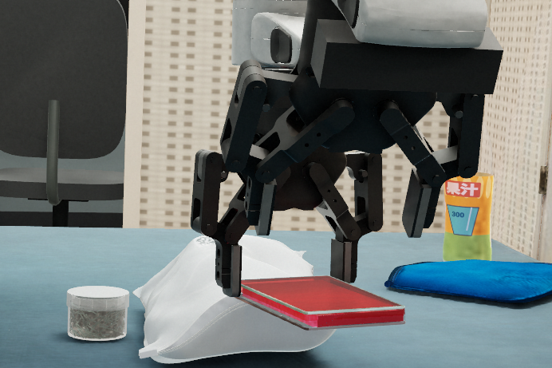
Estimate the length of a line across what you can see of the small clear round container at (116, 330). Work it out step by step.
True size: about 5.1 cm
Edge pixels: (67, 323), (126, 324)
Size in pixels = sqrt((126 - 67)^2 + (324 - 323)^2) = 59 px
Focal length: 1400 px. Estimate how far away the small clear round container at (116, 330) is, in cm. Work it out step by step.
Depth = focal length * true size / size in pixels = 1400 * 5.1 / 59 = 121.0 cm
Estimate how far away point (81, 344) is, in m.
1.193
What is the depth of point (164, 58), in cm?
224.6
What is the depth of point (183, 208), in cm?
227.7
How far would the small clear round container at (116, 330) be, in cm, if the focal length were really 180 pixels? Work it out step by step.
Depth = focal length * true size / size in pixels = 180 * 5.1 / 59 = 15.6 cm
